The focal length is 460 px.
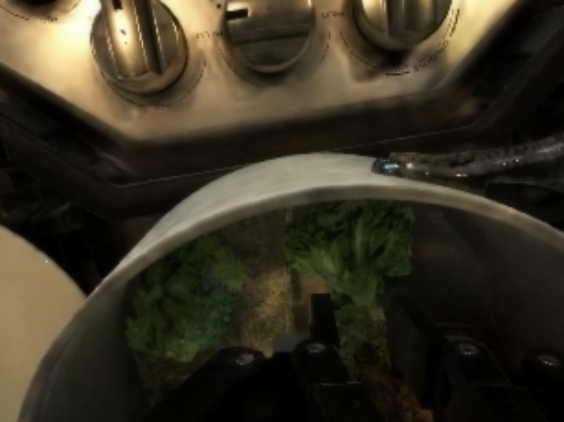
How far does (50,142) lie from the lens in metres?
0.236

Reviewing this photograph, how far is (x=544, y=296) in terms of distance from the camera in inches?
7.15

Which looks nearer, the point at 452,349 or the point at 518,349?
the point at 452,349

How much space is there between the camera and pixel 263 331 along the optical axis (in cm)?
20.5

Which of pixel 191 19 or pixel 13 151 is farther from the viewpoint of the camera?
pixel 191 19

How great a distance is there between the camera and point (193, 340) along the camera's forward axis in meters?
0.171

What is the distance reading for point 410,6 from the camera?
0.201 m

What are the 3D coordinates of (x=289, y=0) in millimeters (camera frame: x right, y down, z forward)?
(2, -86, 198)

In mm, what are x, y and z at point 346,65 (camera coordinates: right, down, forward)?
(31, -73, 242)

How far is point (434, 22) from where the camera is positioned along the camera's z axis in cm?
20.3

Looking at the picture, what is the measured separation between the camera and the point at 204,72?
9.43 inches

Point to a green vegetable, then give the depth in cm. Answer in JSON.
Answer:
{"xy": [193, 276], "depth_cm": 18.3}

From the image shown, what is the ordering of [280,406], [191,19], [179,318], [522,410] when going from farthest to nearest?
1. [191,19]
2. [179,318]
3. [280,406]
4. [522,410]

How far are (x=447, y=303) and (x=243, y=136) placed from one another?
5.33 inches

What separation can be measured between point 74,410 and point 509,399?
145 millimetres

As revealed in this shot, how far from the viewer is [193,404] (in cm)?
9.6

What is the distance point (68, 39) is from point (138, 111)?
0.157 ft

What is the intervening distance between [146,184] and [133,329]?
0.068 m
